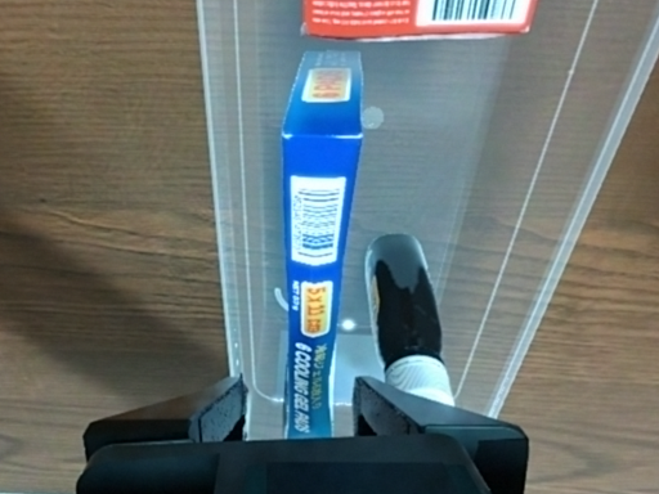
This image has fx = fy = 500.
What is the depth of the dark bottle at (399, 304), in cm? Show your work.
True size ≈ 3.5 cm
Opposite edges: (369, 309), (436, 300)
Apparent size = √((436 − 369)² + (309 − 300)²) = 68 px
Depth = focal length × true size / apparent size = 500 × 3.5 / 68 = 25.7 cm
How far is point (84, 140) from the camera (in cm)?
27.6
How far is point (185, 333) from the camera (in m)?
0.365
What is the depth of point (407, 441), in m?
0.091
